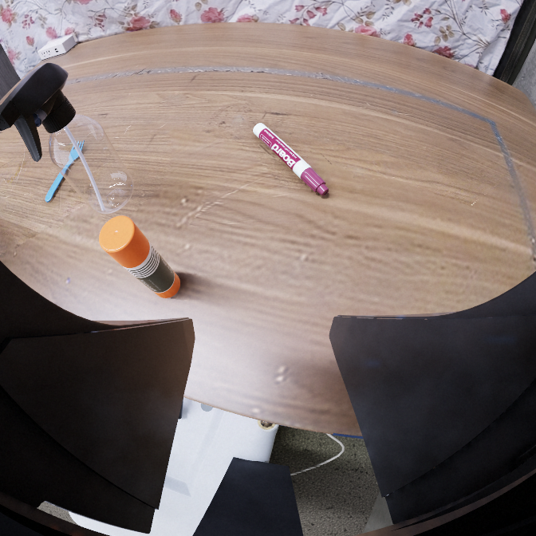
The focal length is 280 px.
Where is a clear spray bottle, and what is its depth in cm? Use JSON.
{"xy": [86, 170], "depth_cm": 23.0}
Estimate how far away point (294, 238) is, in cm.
26.8
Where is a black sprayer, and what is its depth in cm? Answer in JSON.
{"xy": [42, 104], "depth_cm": 16.2}
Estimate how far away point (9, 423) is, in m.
0.017
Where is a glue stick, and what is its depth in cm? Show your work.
Pixel: (161, 270)
Edge pixels: (144, 284), (166, 262)
Size in the image = sqrt((166 - 144)^2 + (284 - 262)^2) = 31 px
Physical size: about 2.5 cm
Depth = focal length * physical size / size in the image = 280 * 2.5 / 31 = 22.6 cm
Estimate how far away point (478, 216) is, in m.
0.257
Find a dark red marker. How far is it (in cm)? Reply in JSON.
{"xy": [280, 151], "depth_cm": 30.3}
